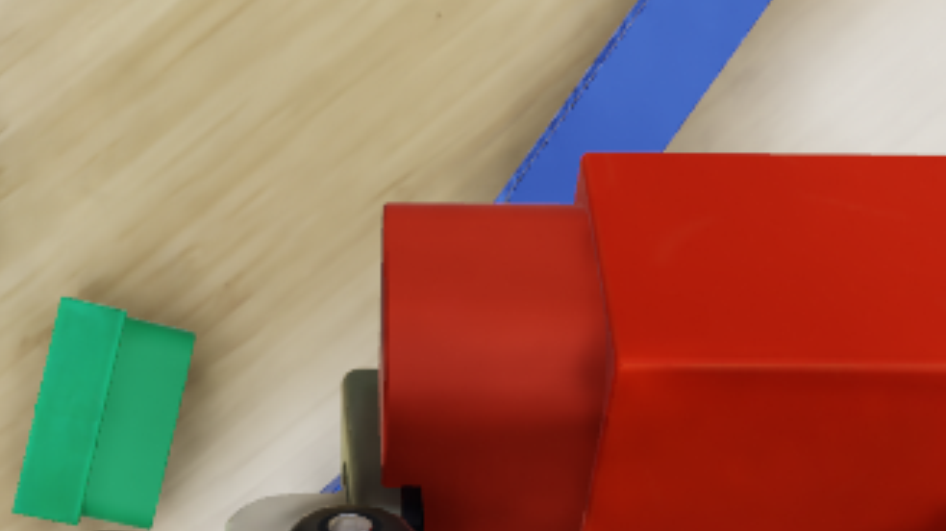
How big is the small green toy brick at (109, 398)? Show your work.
True span ≈ 5.8 cm
Edge pixels: (82, 515), (128, 317)
Span in the image = √((128 - 82)² + (515 - 317)²) = 203 px
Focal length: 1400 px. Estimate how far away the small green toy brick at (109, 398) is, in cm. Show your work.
Depth = focal length × true span / span in the image = 1400 × 5.8 / 203 = 40.0 cm
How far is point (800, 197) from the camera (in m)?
0.138
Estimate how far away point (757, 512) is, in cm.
13.7
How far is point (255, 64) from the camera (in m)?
0.426
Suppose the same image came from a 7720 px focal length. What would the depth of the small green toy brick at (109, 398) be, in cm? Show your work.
Depth = focal length × true span / span in the image = 7720 × 5.8 / 203 = 220.6 cm
